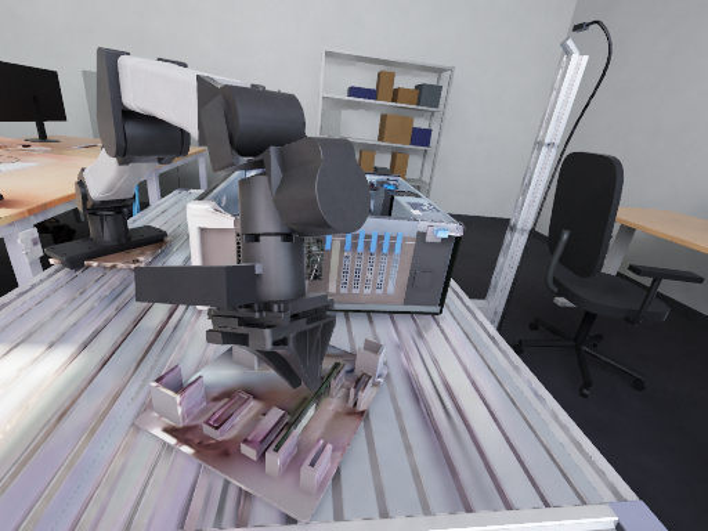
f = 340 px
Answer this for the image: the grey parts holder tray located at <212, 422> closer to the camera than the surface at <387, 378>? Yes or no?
Yes
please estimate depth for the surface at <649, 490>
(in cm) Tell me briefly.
The scene depth at the surface at <649, 490> is 124.8 centimeters.
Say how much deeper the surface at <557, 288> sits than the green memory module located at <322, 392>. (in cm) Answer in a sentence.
From the viewpoint, the surface at <557, 288> is farther than the green memory module located at <322, 392> by approximately 138.6 centimeters.
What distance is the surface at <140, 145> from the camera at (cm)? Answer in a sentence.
From the lens, the surface at <140, 145> is about 42.7 centimeters away.
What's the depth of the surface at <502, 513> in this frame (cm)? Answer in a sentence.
The photo places the surface at <502, 513> at a depth of 31.0 centimeters.
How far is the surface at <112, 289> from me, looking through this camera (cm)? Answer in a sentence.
The distance from the camera to the surface at <112, 289> is 59.2 centimeters.
